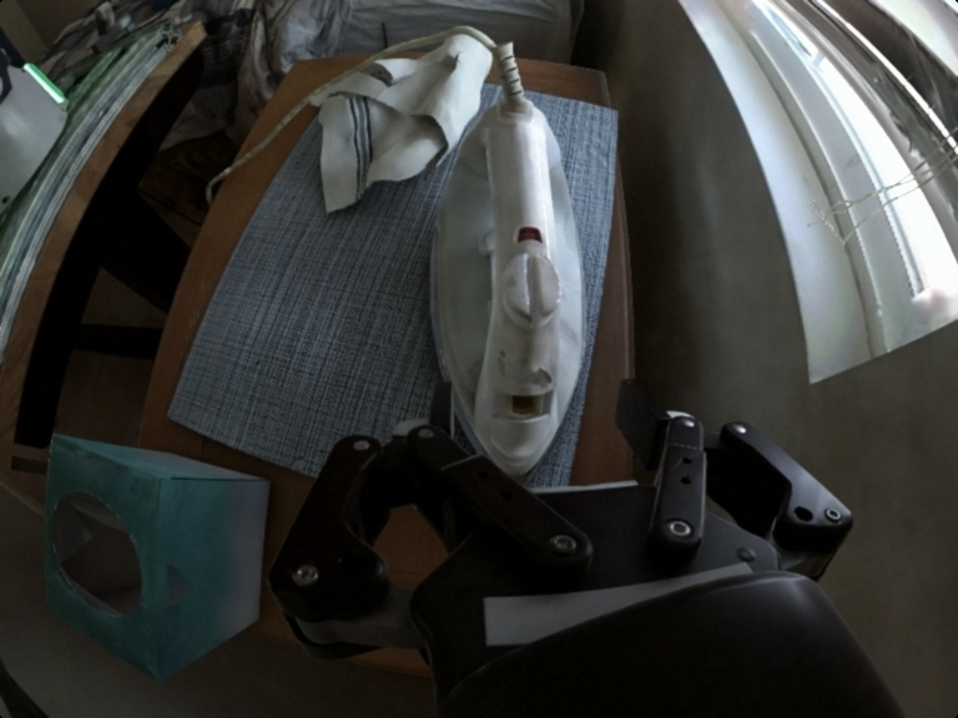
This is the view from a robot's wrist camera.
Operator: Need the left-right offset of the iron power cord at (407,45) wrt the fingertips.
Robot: Left 6.5 centimeters
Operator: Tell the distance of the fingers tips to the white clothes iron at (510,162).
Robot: 12.4 centimeters
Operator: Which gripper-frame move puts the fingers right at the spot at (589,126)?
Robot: Right 10.6 centimeters, up 16.9 centimeters, forward 28.7 centimeters
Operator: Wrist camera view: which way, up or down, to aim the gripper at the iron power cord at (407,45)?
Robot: Up
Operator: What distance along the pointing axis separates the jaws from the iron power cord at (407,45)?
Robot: 11.0 centimeters
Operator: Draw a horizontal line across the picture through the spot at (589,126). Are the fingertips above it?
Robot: No
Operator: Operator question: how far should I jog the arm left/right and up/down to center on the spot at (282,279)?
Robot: Left 18.5 centimeters, up 2.3 centimeters
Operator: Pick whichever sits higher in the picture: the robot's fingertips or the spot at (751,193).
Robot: The spot at (751,193)
